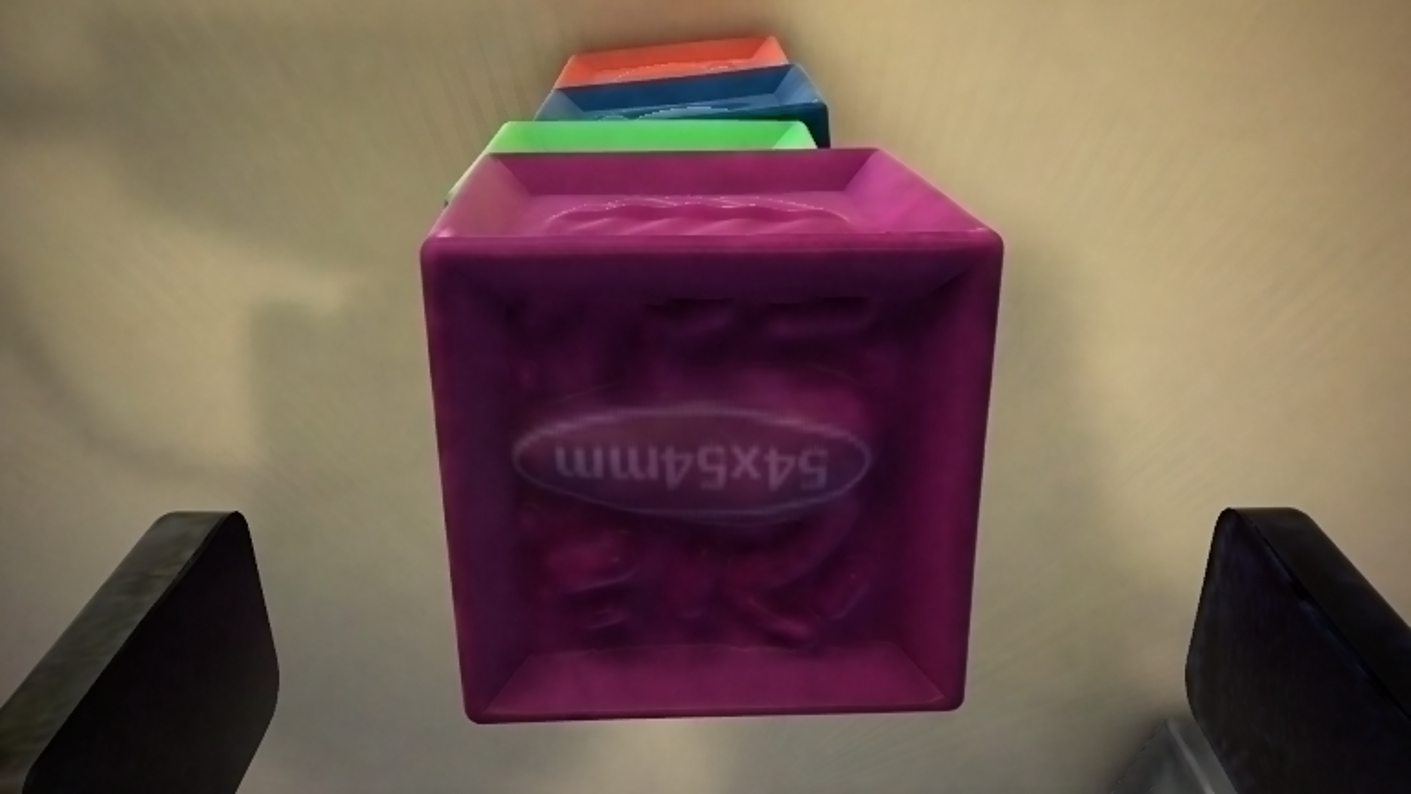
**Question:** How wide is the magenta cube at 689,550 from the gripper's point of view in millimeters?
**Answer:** Something like 54 millimeters.

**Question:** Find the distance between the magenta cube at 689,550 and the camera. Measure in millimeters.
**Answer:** Its depth is about 124 millimeters.

